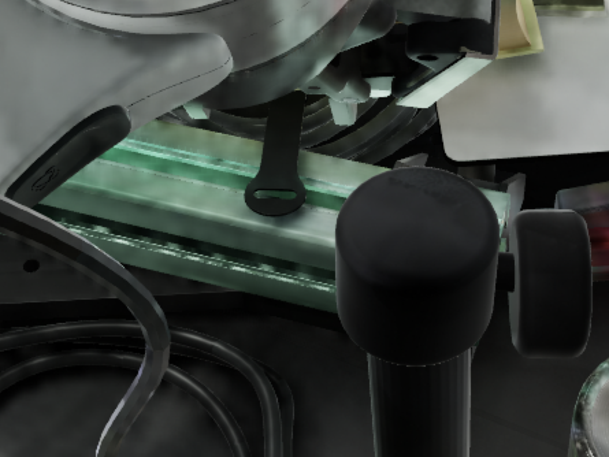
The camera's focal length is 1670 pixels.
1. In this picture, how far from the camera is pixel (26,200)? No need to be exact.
34 centimetres
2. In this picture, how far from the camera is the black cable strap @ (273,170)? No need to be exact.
57 centimetres
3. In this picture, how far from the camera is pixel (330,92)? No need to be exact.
47 centimetres
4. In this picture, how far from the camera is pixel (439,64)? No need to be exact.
45 centimetres
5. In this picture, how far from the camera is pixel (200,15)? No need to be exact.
31 centimetres
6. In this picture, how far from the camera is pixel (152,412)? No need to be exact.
58 centimetres
